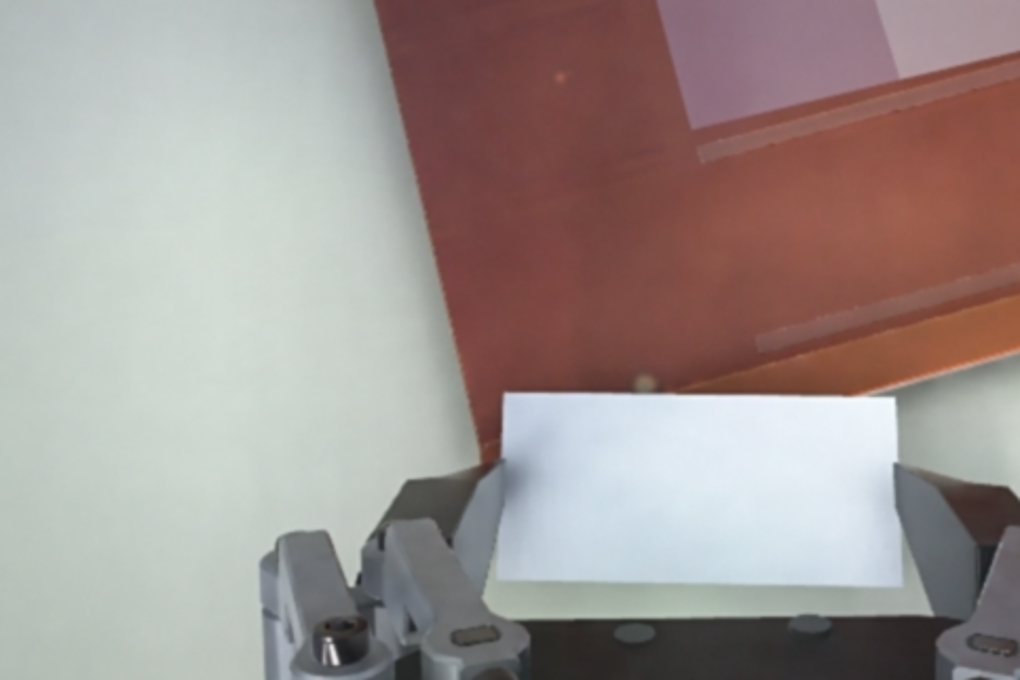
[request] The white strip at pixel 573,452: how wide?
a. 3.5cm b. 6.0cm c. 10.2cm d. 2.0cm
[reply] a
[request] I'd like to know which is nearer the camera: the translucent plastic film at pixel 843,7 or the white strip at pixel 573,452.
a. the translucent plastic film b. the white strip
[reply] b
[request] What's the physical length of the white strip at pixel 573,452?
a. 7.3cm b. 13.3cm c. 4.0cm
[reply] a
